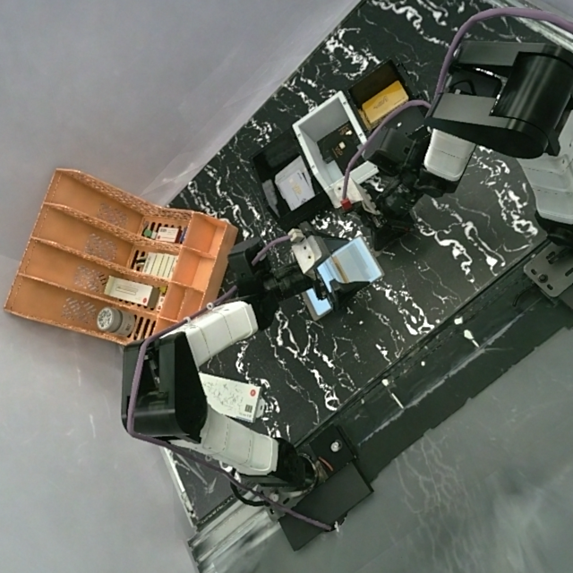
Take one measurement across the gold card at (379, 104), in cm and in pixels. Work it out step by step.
Actual size ≈ 8.5 cm
Edges: (366, 113), (403, 89)
Apparent size = √((403 − 366)² + (113 − 89)²) = 44 px
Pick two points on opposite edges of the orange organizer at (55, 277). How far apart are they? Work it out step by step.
Actual size ≈ 36.7 cm
Edges: (98, 336), (145, 200)
Apparent size = √((145 − 98)² + (336 − 200)²) = 144 px
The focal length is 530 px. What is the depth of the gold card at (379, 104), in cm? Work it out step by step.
Distance from the camera = focal length × actual size / apparent size = 530 × 8.5 / 44 = 102.4 cm
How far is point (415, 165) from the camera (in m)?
0.801
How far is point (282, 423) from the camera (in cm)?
101.7
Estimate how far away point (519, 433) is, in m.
0.803
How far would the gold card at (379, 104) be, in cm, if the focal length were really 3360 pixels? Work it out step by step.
Distance from the camera = focal length × actual size / apparent size = 3360 × 8.5 / 44 = 649.1 cm
